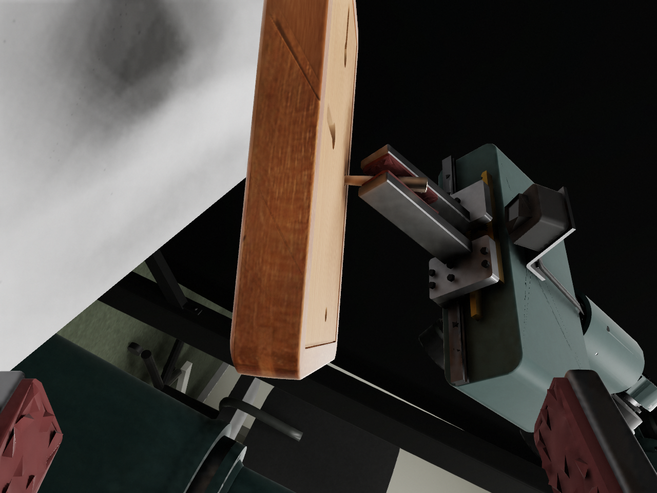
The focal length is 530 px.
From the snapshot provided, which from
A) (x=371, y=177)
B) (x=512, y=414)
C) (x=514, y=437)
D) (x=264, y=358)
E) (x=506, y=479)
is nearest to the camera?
(x=264, y=358)

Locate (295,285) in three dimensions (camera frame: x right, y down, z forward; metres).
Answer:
(-0.009, 0.011, 0.148)

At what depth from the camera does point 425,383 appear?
1478mm

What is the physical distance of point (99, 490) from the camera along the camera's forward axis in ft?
1.41

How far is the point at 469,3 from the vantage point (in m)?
1.14

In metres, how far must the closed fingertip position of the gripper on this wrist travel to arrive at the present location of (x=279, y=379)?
1.34

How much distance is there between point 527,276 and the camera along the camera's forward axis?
277 millimetres

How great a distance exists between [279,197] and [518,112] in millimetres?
1137

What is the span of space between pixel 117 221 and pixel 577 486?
10.56 inches

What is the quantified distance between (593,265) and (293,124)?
4.052 feet

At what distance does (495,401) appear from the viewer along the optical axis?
265 mm

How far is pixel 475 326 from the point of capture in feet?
0.87

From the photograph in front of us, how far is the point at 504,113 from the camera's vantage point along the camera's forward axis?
1.17 m

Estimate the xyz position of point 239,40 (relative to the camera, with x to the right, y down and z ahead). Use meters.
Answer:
(-0.058, -0.134, 0.342)

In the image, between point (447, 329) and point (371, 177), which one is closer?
point (371, 177)

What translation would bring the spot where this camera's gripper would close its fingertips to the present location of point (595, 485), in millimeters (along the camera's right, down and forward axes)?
(44, 5, -19)

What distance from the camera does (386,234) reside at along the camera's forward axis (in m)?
1.34

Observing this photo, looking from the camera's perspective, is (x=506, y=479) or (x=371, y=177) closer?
(x=371, y=177)

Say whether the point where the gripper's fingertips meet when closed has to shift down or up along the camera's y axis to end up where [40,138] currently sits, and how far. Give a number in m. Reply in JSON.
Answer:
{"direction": "up", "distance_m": 0.071}

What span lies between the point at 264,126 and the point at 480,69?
3.700 feet

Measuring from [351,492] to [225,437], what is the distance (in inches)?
61.36

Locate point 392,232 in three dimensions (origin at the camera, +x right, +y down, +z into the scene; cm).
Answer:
(16.4, -3.6, 133.6)

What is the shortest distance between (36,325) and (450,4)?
1130 millimetres

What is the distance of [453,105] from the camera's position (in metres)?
1.20

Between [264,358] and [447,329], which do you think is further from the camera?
[447,329]

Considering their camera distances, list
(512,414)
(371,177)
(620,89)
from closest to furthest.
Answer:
1. (371,177)
2. (512,414)
3. (620,89)

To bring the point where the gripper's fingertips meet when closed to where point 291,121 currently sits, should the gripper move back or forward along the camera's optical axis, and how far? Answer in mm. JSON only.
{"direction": "forward", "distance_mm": 61}
